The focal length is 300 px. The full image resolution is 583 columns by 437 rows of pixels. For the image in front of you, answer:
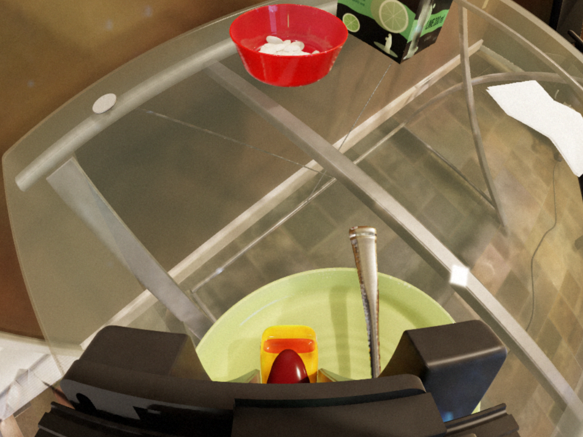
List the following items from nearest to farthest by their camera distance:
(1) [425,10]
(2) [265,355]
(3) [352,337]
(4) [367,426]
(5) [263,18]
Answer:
(4) [367,426]
(2) [265,355]
(3) [352,337]
(1) [425,10]
(5) [263,18]

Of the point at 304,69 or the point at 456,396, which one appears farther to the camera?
the point at 304,69

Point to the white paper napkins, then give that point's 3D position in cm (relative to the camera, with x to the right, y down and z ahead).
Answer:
[569,127], at (41.3, -13.1, 28.7)

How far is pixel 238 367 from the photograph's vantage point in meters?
0.166

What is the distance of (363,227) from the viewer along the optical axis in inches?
7.20

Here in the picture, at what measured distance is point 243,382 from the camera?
102 mm

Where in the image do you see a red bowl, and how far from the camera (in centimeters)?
(288,24), 29.5 centimeters

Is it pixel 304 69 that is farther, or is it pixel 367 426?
pixel 304 69

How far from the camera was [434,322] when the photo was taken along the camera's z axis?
174 millimetres

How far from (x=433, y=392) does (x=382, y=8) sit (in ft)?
1.169

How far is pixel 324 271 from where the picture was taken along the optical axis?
175mm

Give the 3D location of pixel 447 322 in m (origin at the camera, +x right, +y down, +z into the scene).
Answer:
(0.101, 0.067, 0.166)

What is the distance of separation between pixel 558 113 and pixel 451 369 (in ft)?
1.614

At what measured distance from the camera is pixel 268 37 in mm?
298

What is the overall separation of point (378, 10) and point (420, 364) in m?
0.357

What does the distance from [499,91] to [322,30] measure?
0.244 meters

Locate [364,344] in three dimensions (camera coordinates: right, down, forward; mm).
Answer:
(47, 81, 174)

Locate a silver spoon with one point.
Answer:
(365,257)

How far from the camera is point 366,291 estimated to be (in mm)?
167

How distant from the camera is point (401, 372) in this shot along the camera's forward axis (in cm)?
5.0
